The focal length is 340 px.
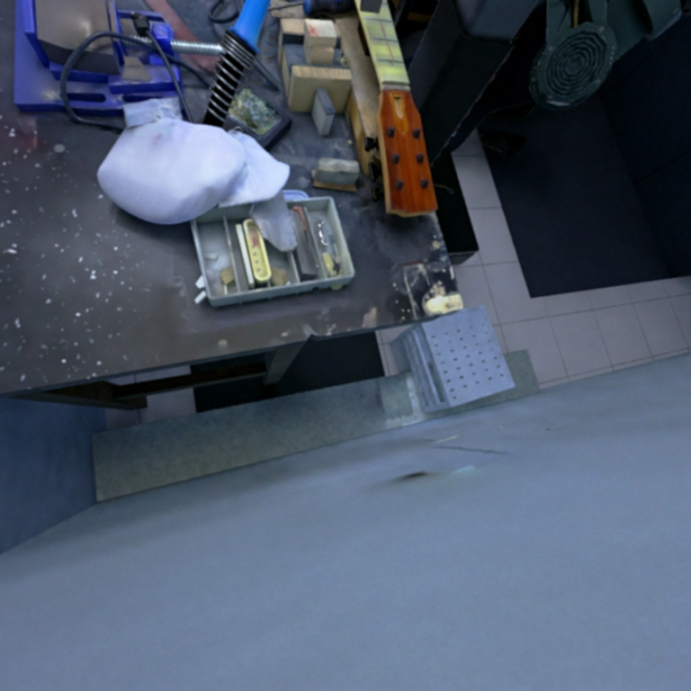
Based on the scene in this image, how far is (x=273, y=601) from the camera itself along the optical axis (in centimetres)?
24.0

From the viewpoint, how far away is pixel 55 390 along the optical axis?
578mm

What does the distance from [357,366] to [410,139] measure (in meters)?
0.928

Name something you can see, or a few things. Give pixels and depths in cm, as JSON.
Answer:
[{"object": "grey sanding block", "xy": [329, 174], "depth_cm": 46.9}, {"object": "white plastic bag", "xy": [213, 160], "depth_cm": 36.6}, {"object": "pale yellow oval case", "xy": [255, 239], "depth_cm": 41.7}, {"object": "black power cord", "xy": [145, 25], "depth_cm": 41.6}]

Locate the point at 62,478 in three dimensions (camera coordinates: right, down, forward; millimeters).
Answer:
(-651, 305, 775)

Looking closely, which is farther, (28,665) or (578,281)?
(578,281)

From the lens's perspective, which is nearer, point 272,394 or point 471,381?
point 471,381

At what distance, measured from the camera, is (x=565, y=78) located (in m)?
0.306

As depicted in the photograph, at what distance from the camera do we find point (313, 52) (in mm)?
454

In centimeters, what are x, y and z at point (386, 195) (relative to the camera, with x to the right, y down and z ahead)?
(5.6, -20.3, 45.7)

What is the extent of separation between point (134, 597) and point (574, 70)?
1.993 ft

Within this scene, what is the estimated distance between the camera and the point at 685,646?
139mm

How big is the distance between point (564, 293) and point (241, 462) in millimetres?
1684

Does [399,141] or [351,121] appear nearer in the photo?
[399,141]

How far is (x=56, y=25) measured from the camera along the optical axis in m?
0.384

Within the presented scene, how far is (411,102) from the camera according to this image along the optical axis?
0.462 metres

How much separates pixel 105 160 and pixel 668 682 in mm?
556

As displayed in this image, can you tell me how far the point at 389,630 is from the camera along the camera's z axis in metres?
0.186
